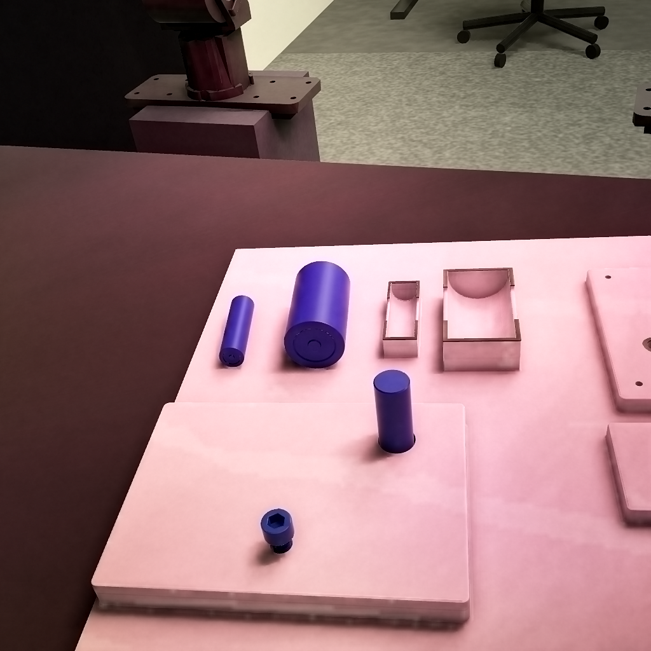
At what distance from the camera does the large blue cylinder at (306, 318) appear? Report lengths in centimeters.
Answer:
The depth is 39.7 cm.
From this vantage point, how far off is point (173, 226)? Report lengths in centimeters.
Answer:
Approximately 57.4 cm.
How far from the camera would you say the thin blue cylinder at (241, 318) is? Report lengths in centimeters.
Answer:
I'd say 43.7 cm.
Which one is closer up, the small blue bolt at (273, 524) or point (149, 145)?
Answer:
The small blue bolt at (273, 524) is nearer the lens.
Give the range difference of point (312, 409) relative to point (511, 597). Report lengths in centimeters.
Answer:
About 7.6 cm.
Which is nearest the camera out of point (294, 343) and point (230, 137)?
Answer:
That would be point (294, 343).
Can you tell how far point (274, 609) is from the camera? Report lengths in centimeters.
Answer:
Around 29.9 cm.
